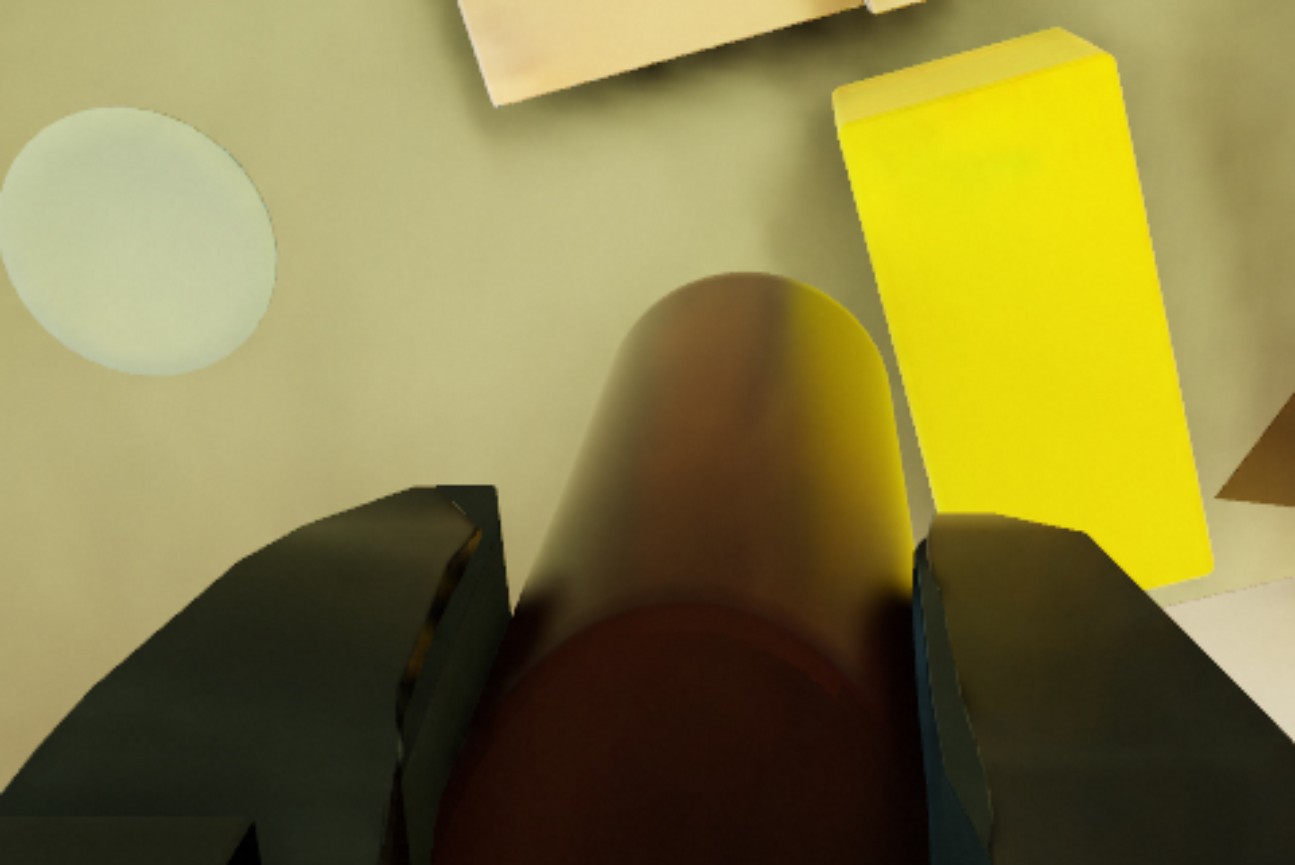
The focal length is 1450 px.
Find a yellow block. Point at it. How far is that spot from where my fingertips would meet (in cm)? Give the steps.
Where the fingertips would meet: at (722, 655), depth ≈ 9.5 cm
Yellow block: at (951, 208), depth ≈ 14.8 cm
Ahead = object depth − fingertip depth = 14.8 − 9.5 = 5.3 cm
Right of the fingertips ≈ 2.0 cm
Down from the fingertips ≈ -3.6 cm
Total distance = √(ahead² + right² + down²) = √(5.3² + 2.0² + (-3.6)²) = 6.7 cm
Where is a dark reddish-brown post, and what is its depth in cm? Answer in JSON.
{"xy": [636, 788], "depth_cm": 6.9}
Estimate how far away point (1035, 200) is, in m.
0.148
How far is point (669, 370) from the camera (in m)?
0.108
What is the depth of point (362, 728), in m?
0.064
